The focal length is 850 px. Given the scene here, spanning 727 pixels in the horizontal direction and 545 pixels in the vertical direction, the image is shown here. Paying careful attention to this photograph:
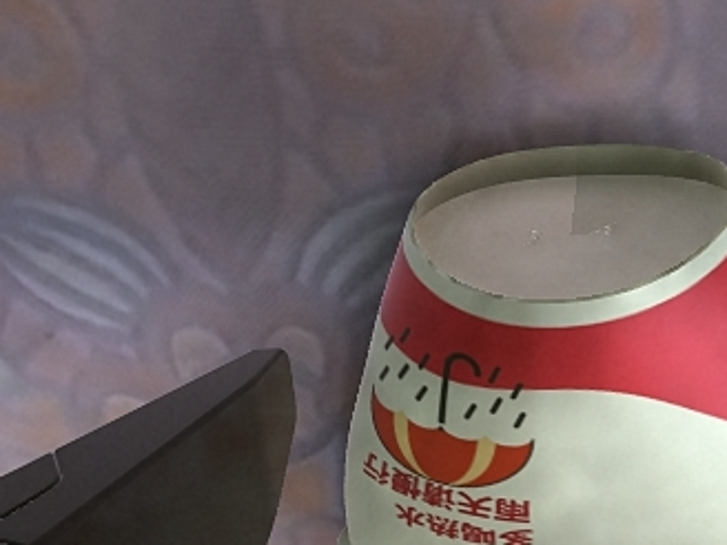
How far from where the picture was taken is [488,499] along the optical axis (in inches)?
5.43

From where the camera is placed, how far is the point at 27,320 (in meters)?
0.181

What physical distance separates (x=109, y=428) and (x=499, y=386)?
2.15 inches

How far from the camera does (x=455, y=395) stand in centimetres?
12.6

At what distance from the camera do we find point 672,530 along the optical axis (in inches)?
5.48

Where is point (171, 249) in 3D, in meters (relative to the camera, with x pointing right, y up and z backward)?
(-0.036, 0.005, -0.171)

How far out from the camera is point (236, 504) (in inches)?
3.69

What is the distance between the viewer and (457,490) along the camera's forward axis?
140 millimetres

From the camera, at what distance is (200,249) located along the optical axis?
0.557 ft

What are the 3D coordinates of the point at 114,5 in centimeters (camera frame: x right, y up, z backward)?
(-4.3, 4.7, -15.5)

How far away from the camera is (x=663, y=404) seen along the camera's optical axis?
0.389ft

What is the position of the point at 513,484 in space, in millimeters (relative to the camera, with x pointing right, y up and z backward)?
(24, -33, -133)

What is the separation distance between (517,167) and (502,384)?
4.6 centimetres

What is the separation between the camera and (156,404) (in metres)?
0.093
